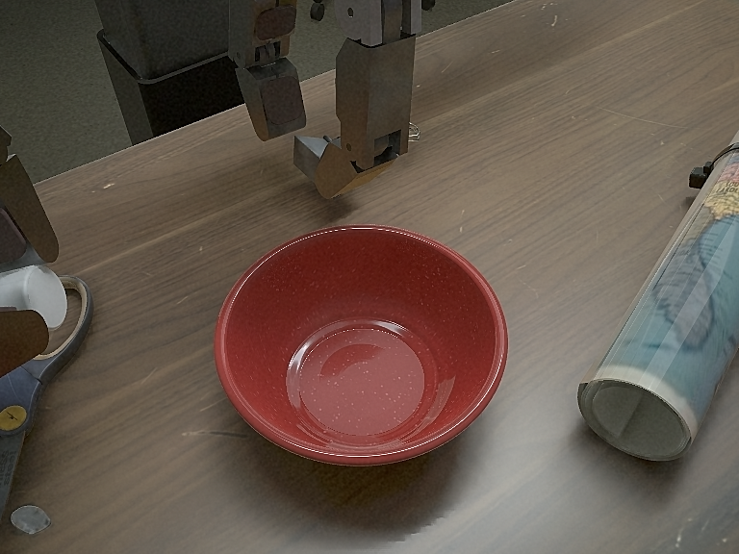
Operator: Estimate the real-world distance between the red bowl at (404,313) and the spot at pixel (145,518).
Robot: 193 millimeters.
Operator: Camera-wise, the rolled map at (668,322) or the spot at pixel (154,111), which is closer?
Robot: The rolled map at (668,322).
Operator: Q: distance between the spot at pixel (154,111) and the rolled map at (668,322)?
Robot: 639 millimeters.
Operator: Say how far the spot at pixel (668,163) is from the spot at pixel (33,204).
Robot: 457 millimeters.
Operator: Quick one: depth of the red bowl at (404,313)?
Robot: 459 millimeters.
